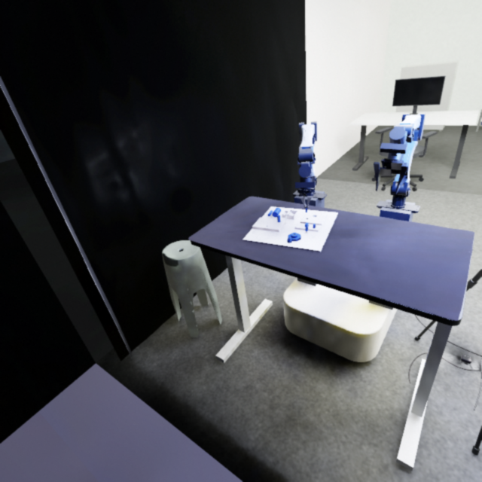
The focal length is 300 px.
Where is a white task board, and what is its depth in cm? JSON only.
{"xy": [266, 225], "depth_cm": 154.0}
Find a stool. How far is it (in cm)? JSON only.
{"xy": [182, 259], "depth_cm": 192.9}
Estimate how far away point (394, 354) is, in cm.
191.2
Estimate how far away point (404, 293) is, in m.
1.039
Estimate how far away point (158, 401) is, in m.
1.840
